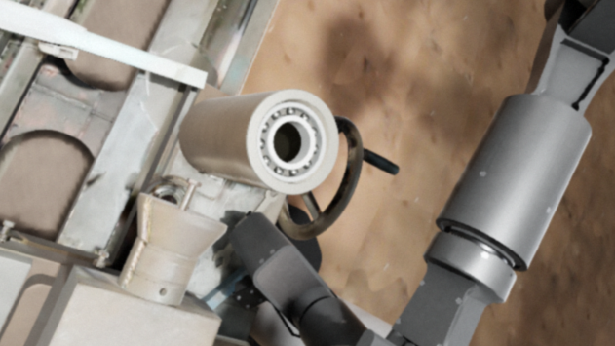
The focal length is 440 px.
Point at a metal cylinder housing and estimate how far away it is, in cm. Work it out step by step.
Position in the image: (217, 147)
Edges: (259, 92), (259, 187)
Span in pixels = 187 − 92 = 95 px
Actual span ≈ 8.4 cm
Depth = focal length × actual span / span in pixels = 440 × 8.4 / 95 = 38.9 cm
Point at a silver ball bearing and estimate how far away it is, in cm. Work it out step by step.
Position in the image: (300, 171)
Edges: (291, 102), (291, 183)
Span in pixels = 183 − 102 = 81 px
Actual span ≈ 7.0 cm
Depth = focal length × actual span / span in pixels = 440 × 7.0 / 81 = 38.0 cm
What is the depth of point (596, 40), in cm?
30.5
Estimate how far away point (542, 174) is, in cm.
27.1
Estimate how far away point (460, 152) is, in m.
1.779
